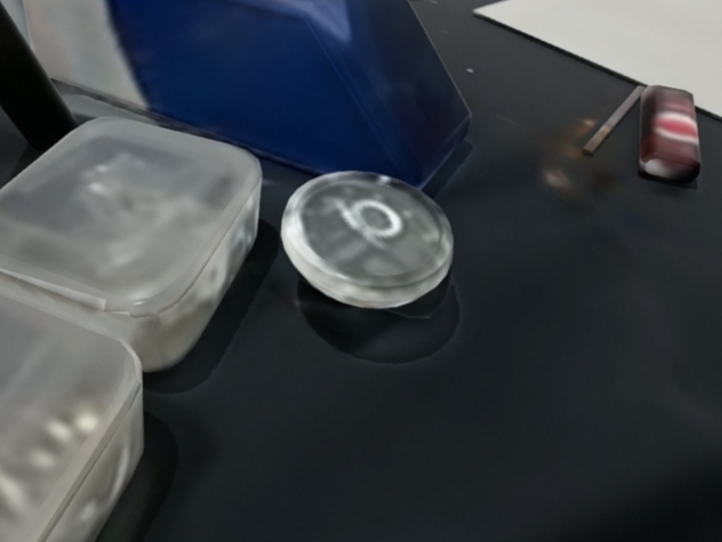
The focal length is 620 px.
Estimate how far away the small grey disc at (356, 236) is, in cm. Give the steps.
Physical size ≈ 4.8 cm
Opposite edges: (281, 221), (452, 257)
Apparent size = √((452 − 281)² + (257 − 221)²) = 175 px
Depth = focal length × physical size / apparent size = 620 × 4.8 / 175 = 17.0 cm
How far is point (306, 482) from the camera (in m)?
0.146
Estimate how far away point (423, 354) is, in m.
0.177
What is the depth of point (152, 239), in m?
0.165
